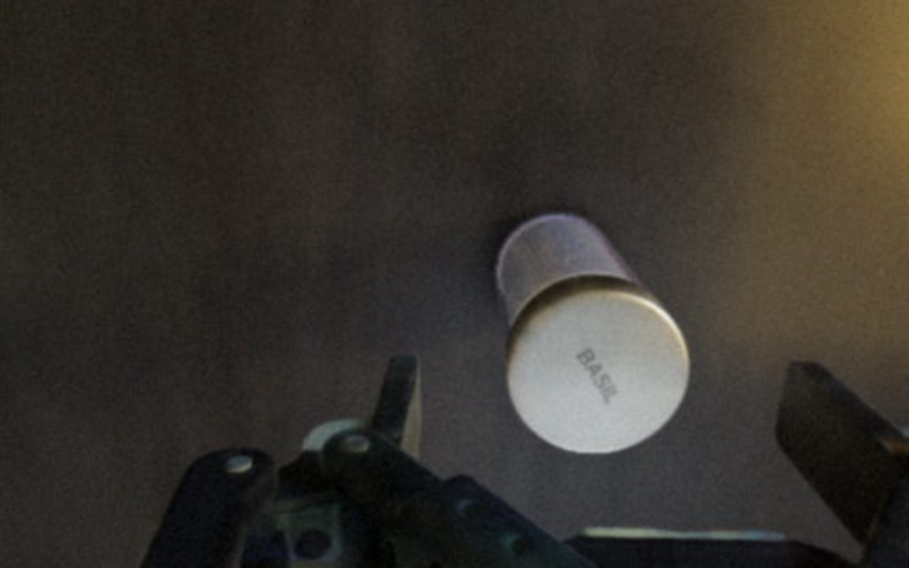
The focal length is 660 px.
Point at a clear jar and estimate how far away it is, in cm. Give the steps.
Position in the image: (553, 236)
Endpoints: (497, 291), (612, 245)
Size in the image = sqrt((612 - 497)^2 + (291 - 245)^2) = 124 px
Actual size ≈ 3.8 cm
Distance = focal length * actual size / size in the image = 660 * 3.8 / 124 = 20.2 cm
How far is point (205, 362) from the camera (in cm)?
26.5
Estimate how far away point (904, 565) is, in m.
0.08
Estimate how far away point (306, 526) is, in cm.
10.7
